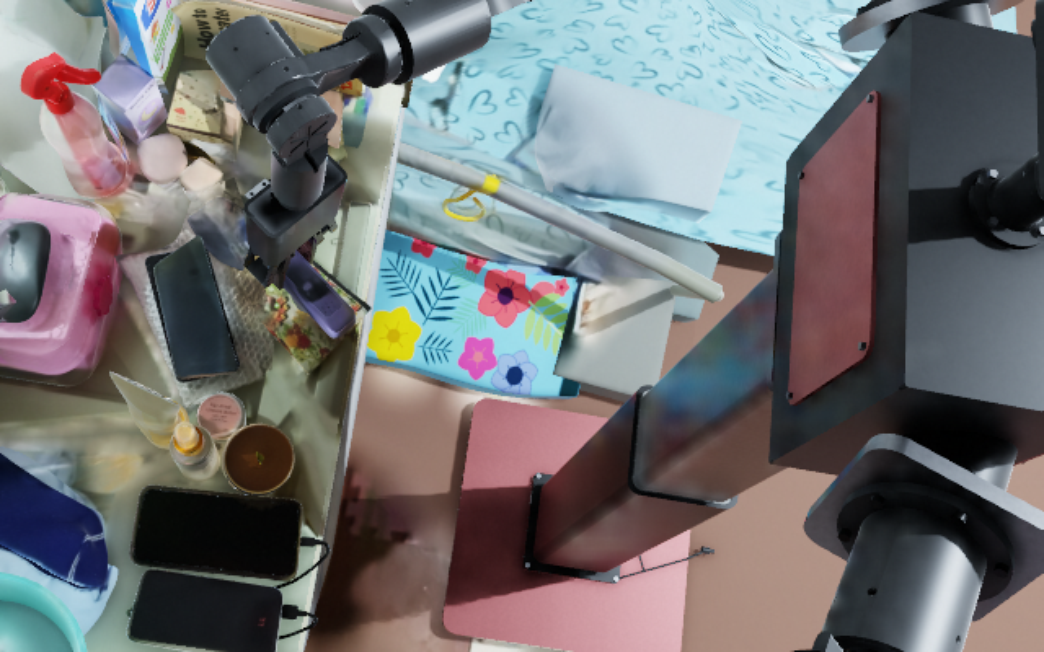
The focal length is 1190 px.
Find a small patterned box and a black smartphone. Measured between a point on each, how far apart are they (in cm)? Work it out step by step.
Small patterned box: at (201, 118), depth ~ 133.7 cm
Black smartphone: at (273, 535), depth ~ 123.5 cm
Difference across the image ~ 46.3 cm
Depth difference = 133.7 - 123.5 = 10.2 cm
Total distance = sqrt(difference across the image**2 + depth difference**2) = sqrt(46.3**2 + 10.2**2) = 47.4 cm
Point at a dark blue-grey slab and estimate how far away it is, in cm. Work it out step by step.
Location: (203, 323)
Edge pixels: (163, 318), (220, 303)
Span in pixels = sqrt((220 - 163)**2 + (318 - 303)**2) = 59 px
Actual span ~ 6.1 cm
Depth = focal length * actual span / span in pixels = 1190 * 6.1 / 59 = 123.0 cm
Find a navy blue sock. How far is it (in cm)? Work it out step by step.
Location: (25, 527)
Edge pixels: (27, 560), (66, 495)
Span in pixels = sqrt((66 - 27)**2 + (560 - 495)**2) = 76 px
Actual span ~ 7.5 cm
Depth = focal length * actual span / span in pixels = 1190 * 7.5 / 76 = 117.4 cm
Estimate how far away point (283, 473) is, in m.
1.210
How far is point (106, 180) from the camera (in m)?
1.309
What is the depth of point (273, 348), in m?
1.303
